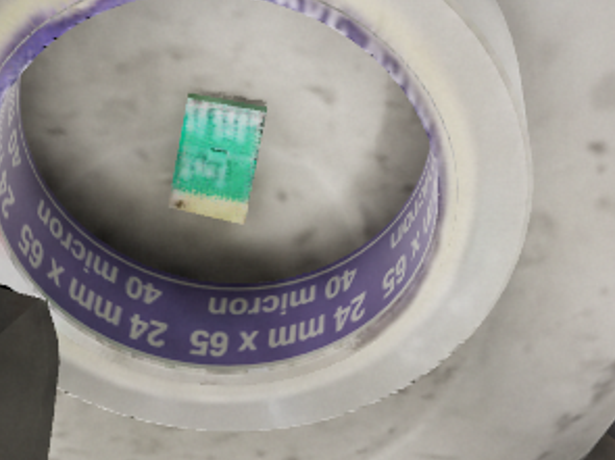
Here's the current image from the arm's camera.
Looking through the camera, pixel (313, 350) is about 27 cm away.
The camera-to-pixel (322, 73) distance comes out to 27 cm.
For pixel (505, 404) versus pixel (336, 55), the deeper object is pixel (505, 404).
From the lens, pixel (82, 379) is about 27 cm away.
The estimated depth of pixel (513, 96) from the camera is 24 cm.
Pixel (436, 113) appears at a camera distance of 24 cm.
